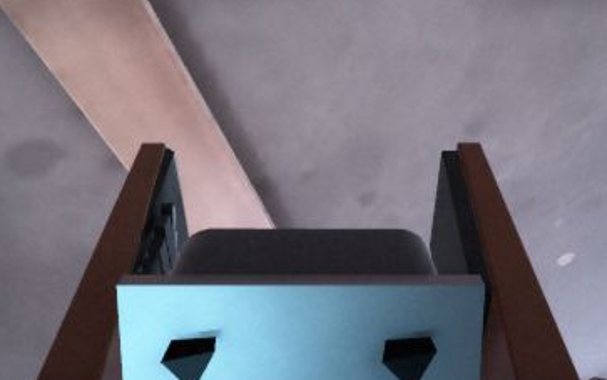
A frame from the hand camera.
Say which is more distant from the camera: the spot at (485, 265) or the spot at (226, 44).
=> The spot at (226, 44).
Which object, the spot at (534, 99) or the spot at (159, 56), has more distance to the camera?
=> The spot at (534, 99).
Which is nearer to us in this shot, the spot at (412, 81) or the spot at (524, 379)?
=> The spot at (524, 379).
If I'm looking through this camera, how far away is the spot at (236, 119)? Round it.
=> About 13 inches.
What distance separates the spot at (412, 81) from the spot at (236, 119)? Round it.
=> About 3 inches.
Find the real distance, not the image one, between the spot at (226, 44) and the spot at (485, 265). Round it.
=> About 8 inches.
